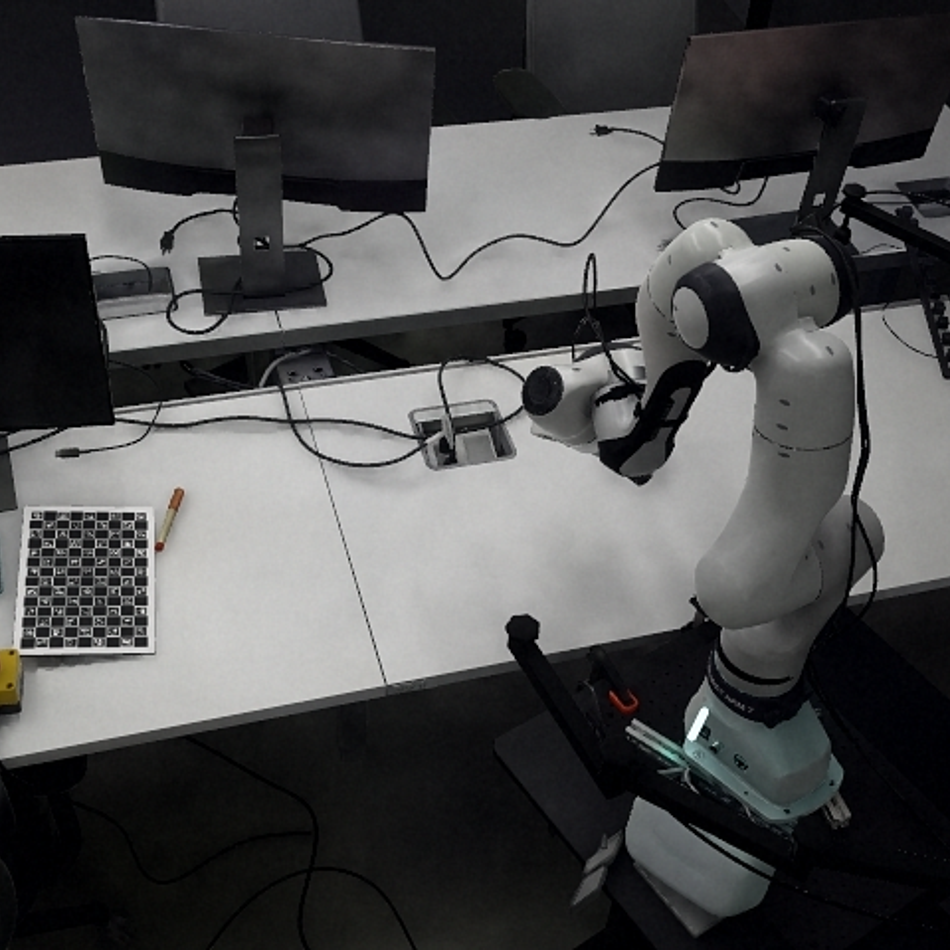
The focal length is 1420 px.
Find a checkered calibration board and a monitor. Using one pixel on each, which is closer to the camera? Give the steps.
Checkered calibration board: pixel (70, 553), depth ≈ 220.6 cm
Monitor: pixel (291, 133), depth ≈ 253.2 cm
Depths: 220.6 < 253.2
Closer to the camera: checkered calibration board
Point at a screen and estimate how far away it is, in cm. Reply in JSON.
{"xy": [812, 82], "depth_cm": 268.7}
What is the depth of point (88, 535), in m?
2.24
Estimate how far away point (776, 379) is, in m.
1.52
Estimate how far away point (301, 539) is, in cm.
228.8
